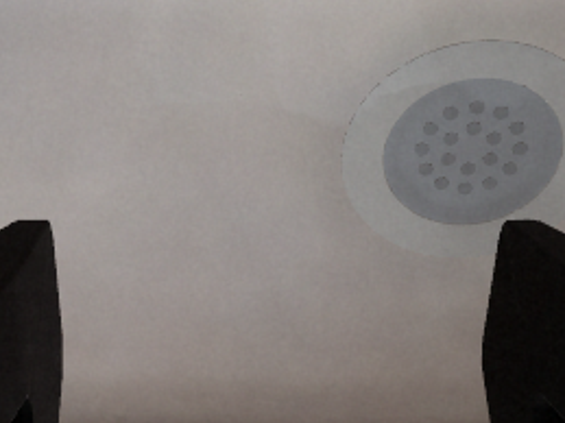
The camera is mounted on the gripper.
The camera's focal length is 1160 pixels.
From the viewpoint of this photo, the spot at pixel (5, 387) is 7.1 centimeters away.
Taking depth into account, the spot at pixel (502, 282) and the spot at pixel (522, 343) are 0.7 centimeters apart.
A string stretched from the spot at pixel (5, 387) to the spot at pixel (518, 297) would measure 3.8 centimeters.
